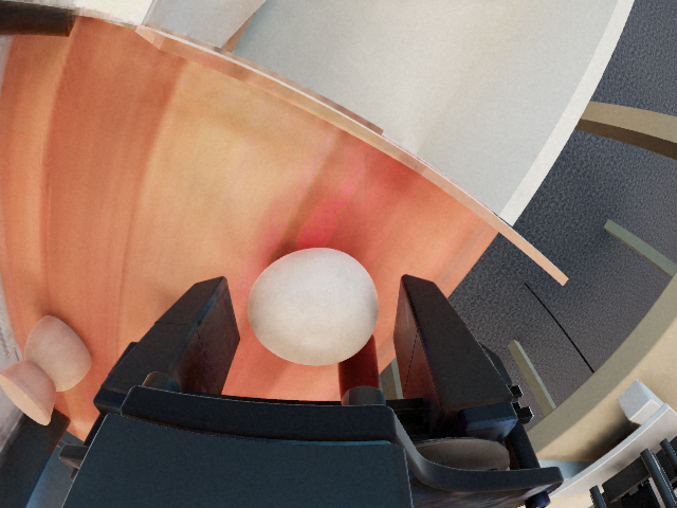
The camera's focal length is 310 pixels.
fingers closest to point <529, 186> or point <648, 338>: Point <529, 186>
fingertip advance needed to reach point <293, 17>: 15.6cm
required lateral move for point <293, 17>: Left
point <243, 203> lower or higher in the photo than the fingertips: Higher
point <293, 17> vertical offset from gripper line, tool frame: 12.7cm up
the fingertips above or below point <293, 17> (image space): Below
